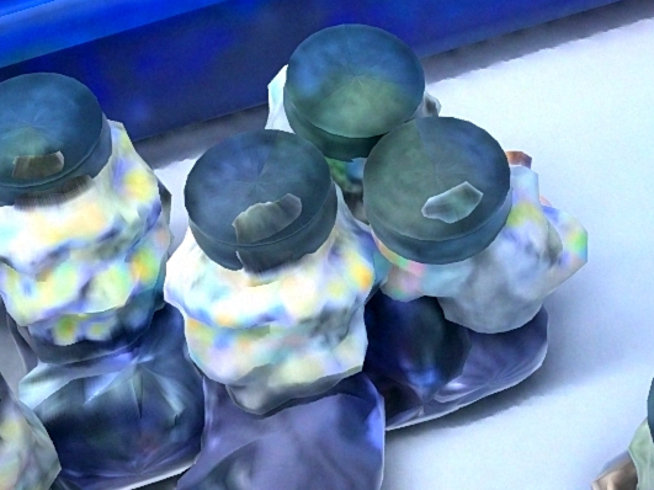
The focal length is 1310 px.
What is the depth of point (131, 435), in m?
0.26
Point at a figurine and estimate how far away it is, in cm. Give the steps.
Position in the image: (451, 192)
Opposite edges: (382, 291), (553, 208)
Apparent size = √((553 − 382)² + (291 − 208)²) = 190 px
Real size ≈ 3.8 cm
Distance = focal length × real size ÷ apparent size = 1310 × 3.8 ÷ 190 = 26.2 cm
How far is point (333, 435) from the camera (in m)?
0.25
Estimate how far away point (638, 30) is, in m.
0.35
